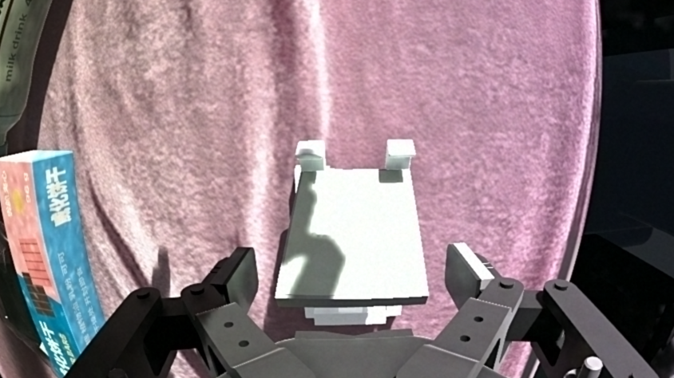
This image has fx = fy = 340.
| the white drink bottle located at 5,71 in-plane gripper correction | Left by 25.2 centimetres and up by 11.5 centimetres |
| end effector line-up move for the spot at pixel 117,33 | Left by 16.5 centimetres and up by 13.1 centimetres |
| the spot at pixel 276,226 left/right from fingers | Left by 4.8 centimetres |
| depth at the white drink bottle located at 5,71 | 13.1 centimetres |
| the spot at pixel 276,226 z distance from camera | 21.2 centimetres |
